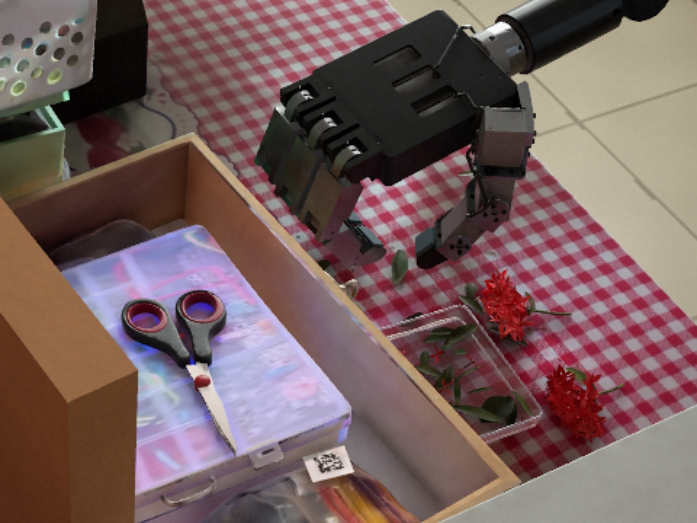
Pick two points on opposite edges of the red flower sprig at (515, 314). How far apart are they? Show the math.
Real span ≈ 4.1 cm
Edge pixels: (499, 339), (529, 294)
Apparent span = √((529 − 499)² + (339 − 294)²) = 54 px
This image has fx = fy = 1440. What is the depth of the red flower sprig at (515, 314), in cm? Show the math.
Distance from the camera = focal length × real span / apparent span = 1440 × 4.1 / 54 = 109.3 cm
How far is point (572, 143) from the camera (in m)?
2.467
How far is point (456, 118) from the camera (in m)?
1.042
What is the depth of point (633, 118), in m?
2.532
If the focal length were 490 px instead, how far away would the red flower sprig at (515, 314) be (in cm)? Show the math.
Distance from the camera = focal length × real span / apparent span = 490 × 4.1 / 54 = 37.2 cm
